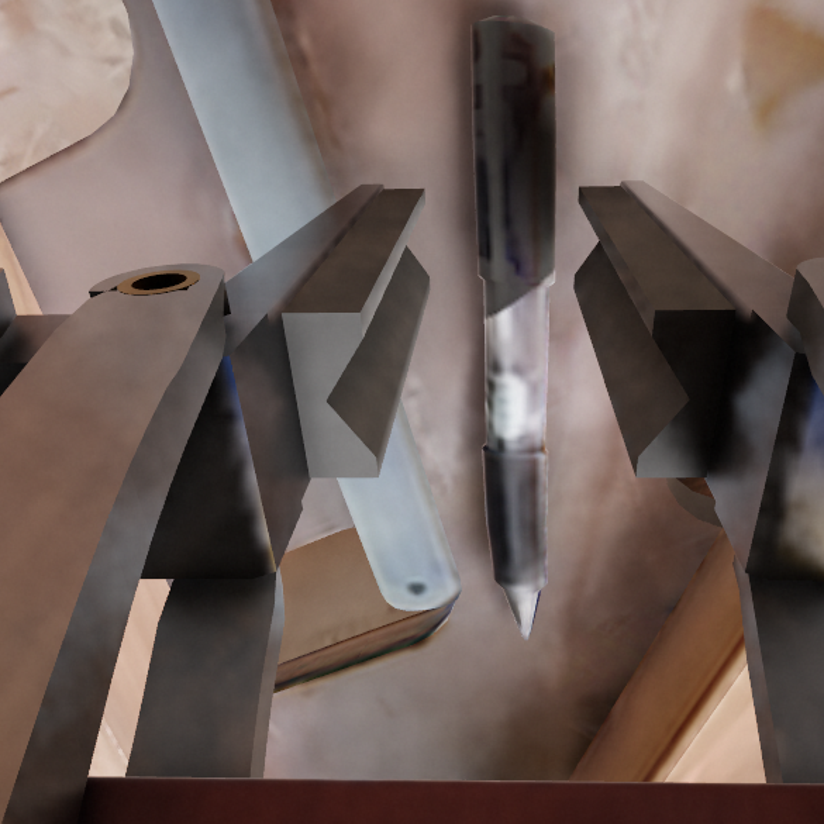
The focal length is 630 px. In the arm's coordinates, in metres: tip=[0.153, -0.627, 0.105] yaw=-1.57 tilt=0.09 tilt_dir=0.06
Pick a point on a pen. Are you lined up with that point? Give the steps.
Pen: pixel (503, 44)
Where the gripper would land: (501, 235)
Error right in the image ~ 0.000 m
Error up in the image ~ 0.034 m
Image right, in the arm's axes = (cos(yaw), sin(yaw)) = (cos(-1.57), sin(-1.57)) = (0.001, -1.000)
Image up, in the arm's axes = (-sin(yaw), cos(yaw)) = (1.000, 0.001)
Move = error right * image right + error up * image up = 0.000 * (0.001, -1.000) + 0.034 * (1.000, 0.001) = (0.034, 0.000) m
Target = tip + move = (0.153, -0.627) + (0.034, 0.000) = (0.187, -0.627) m
Length of the move = sqrt(0.034**2 + 0.000**2) = 0.034 m
Lined up (within 0.02 m)? 0.034 >= 0.02, so no
